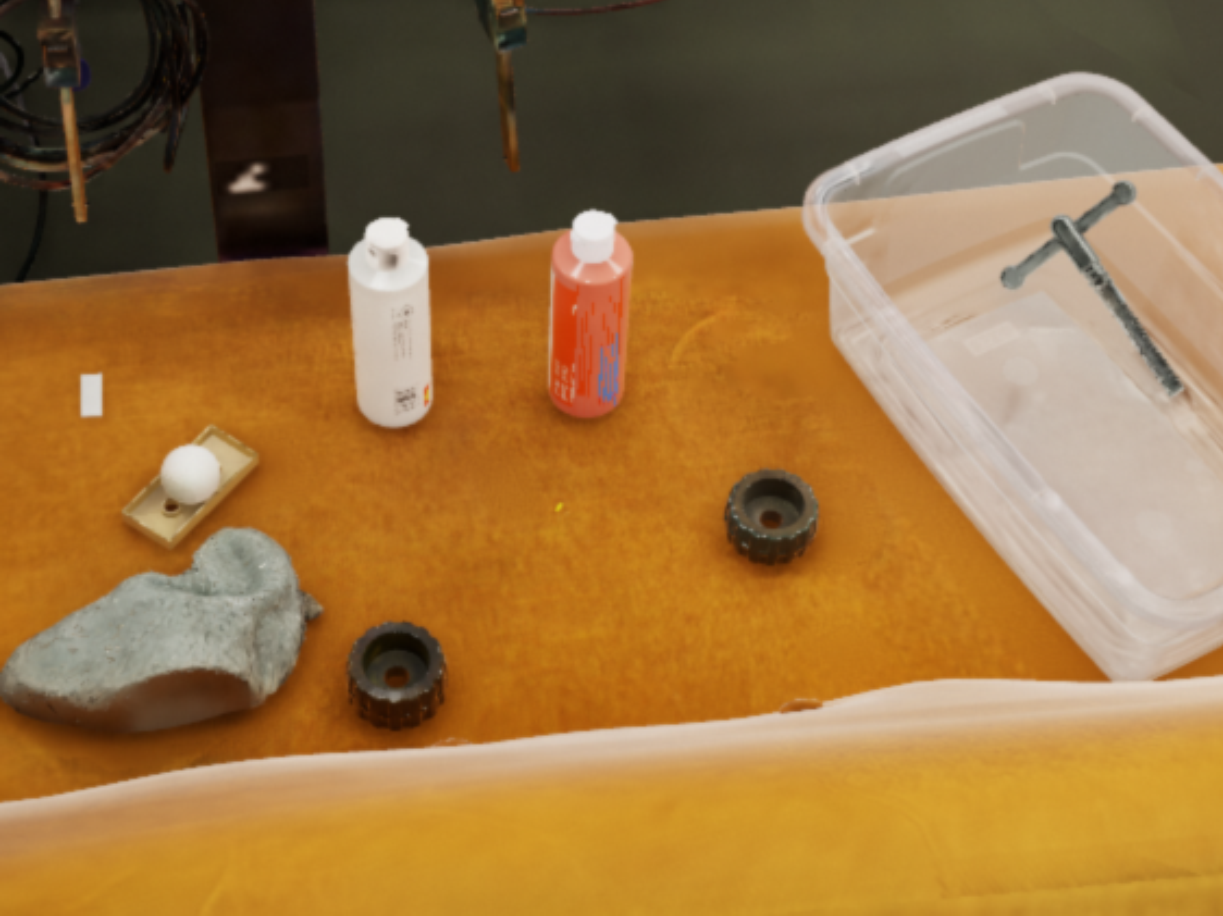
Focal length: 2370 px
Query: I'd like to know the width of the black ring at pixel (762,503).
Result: about 0.2 feet
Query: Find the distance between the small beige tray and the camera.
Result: about 4.9 feet
